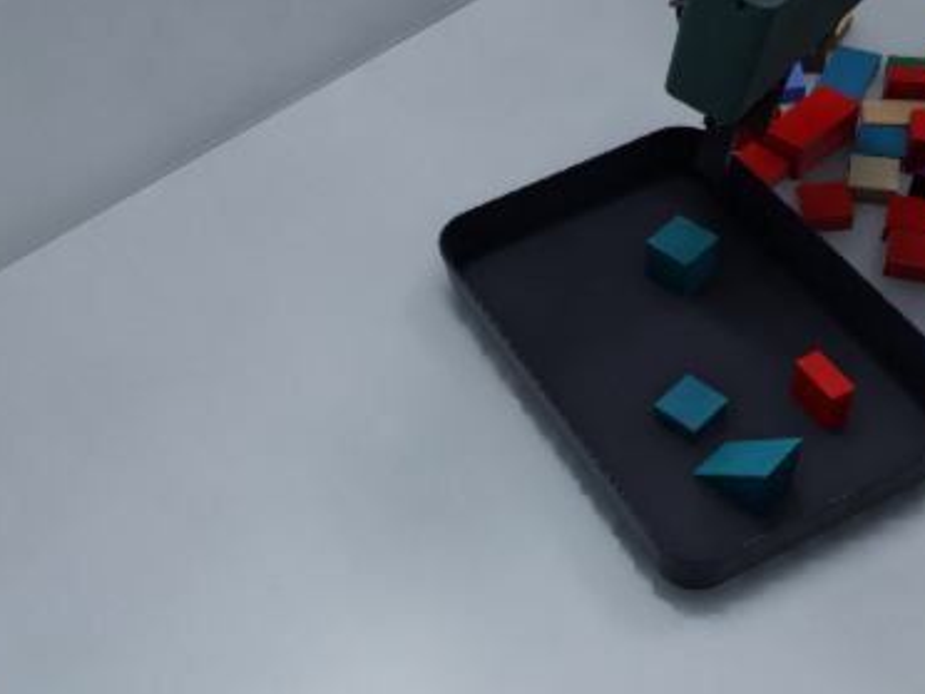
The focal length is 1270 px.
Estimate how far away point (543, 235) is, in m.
0.792
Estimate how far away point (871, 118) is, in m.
0.806
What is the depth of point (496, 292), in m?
0.768
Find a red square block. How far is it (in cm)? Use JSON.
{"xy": [816, 200], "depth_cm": 76.8}
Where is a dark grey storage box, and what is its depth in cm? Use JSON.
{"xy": [605, 317], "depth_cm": 74.5}
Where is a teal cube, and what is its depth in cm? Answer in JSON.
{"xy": [692, 262], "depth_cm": 72.7}
